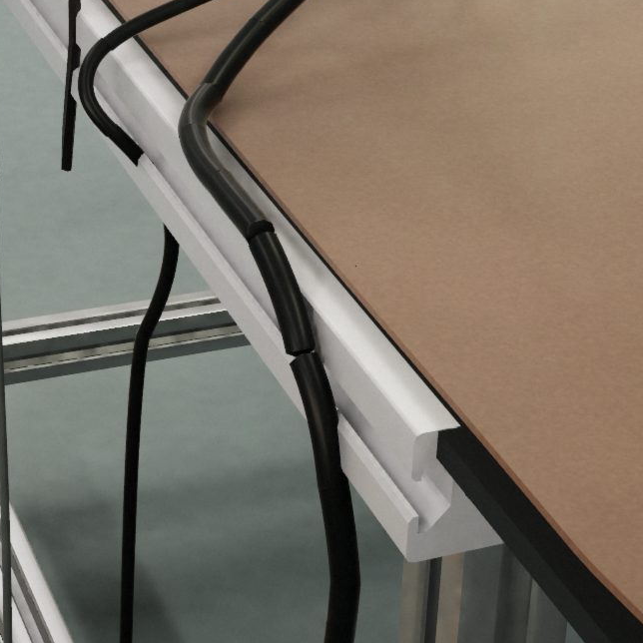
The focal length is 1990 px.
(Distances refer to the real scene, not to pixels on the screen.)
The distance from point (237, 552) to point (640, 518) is 49.9 in.
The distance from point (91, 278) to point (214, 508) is 17.7 in.
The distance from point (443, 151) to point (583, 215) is 2.3 in.
